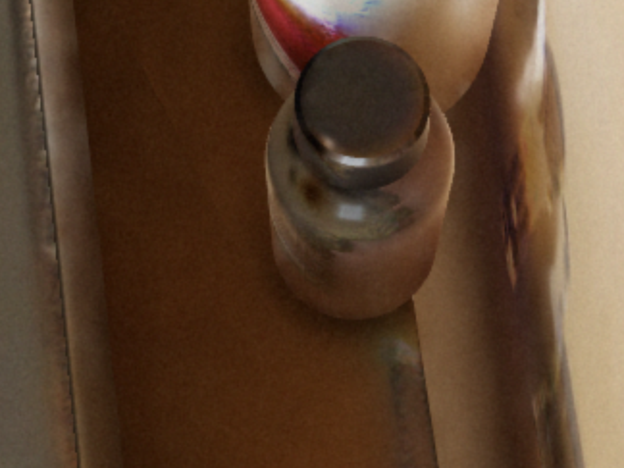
estimated 3D distance, the point at column 216, row 178 to the bottle at column 330, row 251 (centimetres): 10.7
the point at column 133, row 255 camera range (centimetres): 73.5
depth reading for the bottle at column 330, row 251 (centimetres): 64.0
